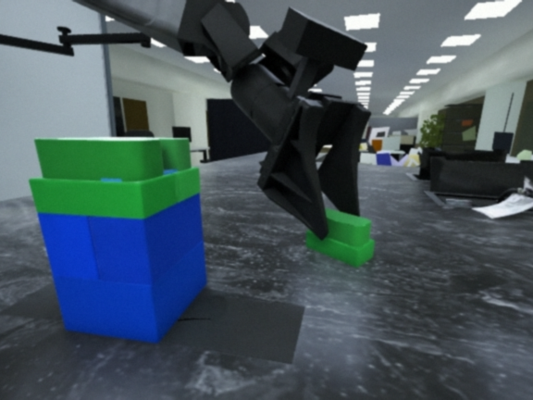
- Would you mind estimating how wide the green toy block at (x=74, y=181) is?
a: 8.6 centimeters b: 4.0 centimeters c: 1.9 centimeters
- b: 4.0 centimeters
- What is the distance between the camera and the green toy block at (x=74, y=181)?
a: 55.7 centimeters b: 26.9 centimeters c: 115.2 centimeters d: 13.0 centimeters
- d: 13.0 centimeters
